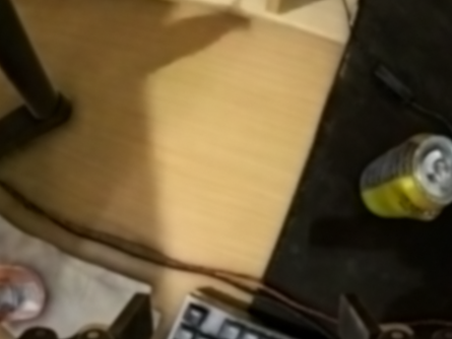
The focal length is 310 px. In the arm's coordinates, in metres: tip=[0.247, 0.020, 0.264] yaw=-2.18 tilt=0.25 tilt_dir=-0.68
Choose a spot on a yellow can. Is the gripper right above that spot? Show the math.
Yellow can: pixel (426, 175)
Going straight down, the gripper lands at: (243, 265)
Offset right in the picture: about 0.141 m
Offset up in the picture: about 0.075 m
Picture right, in the arm's axes = (cos(yaw), sin(yaw)) = (cos(-2.18), sin(-2.18)) = (-0.572, -0.820)
Picture up, in the arm's axes = (-sin(yaw), cos(yaw)) = (0.820, -0.572)
Move = offset right * picture right + offset up * picture up = 0.141 * (-0.572, -0.820) + 0.075 * (0.820, -0.572) = (-0.019, -0.159) m
Target = tip + move = (0.247, 0.020) + (-0.019, -0.159) = (0.228, -0.139) m
Length of the move = sqrt((-0.019)^2 + (-0.159)^2) = 0.160 m
Lined up (within 0.02 m)? 0.160 >= 0.02, so no
